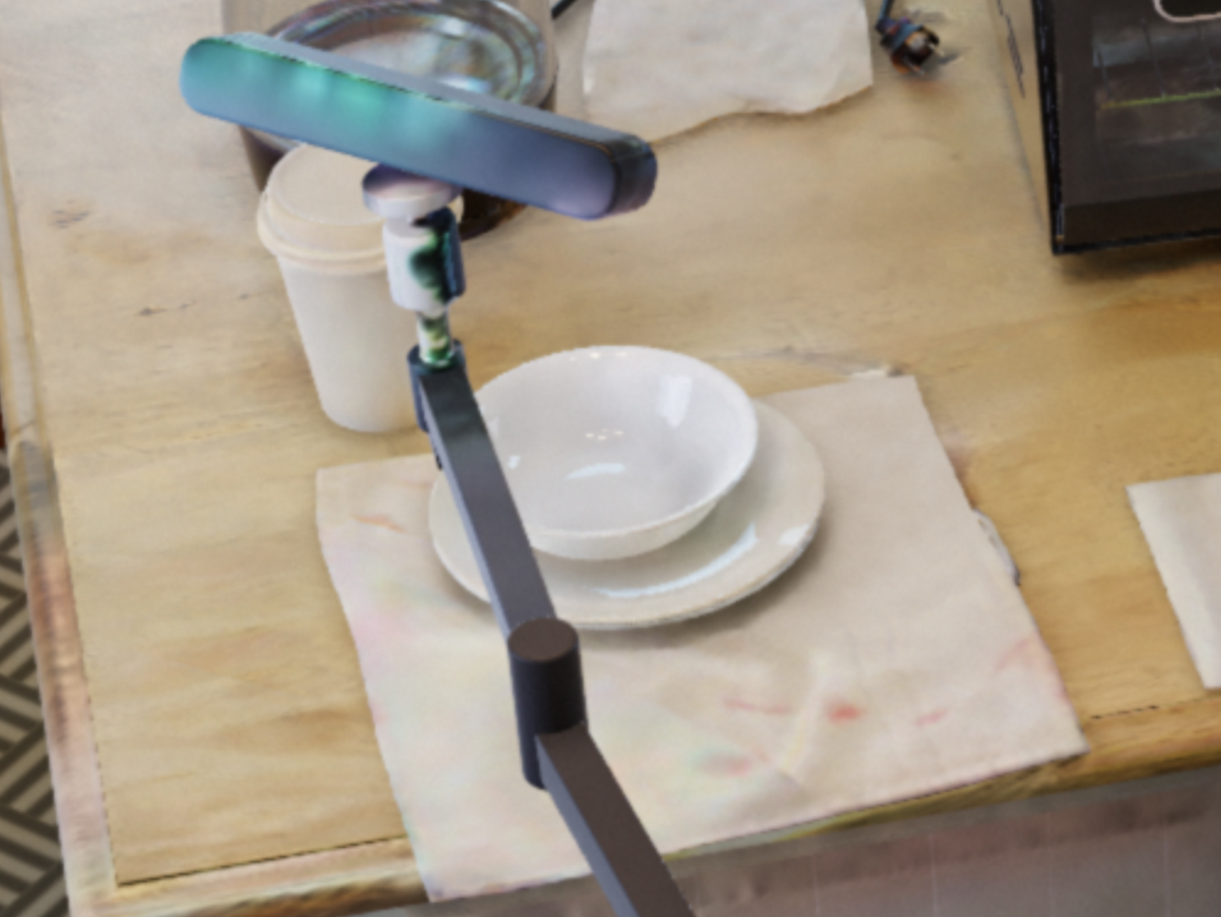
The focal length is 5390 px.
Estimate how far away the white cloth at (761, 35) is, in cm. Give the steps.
Physical span ≈ 14.0 cm
Endpoints: (583, 56), (867, 24)
Span in the image = √((867 - 583)² + (56 - 24)²) = 286 px
Distance from the camera = focal length × physical span / span in the image = 5390 × 14.0 / 286 = 263.8 cm
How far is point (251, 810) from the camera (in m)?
2.236
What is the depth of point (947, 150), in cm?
256.6
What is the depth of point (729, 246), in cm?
252.1
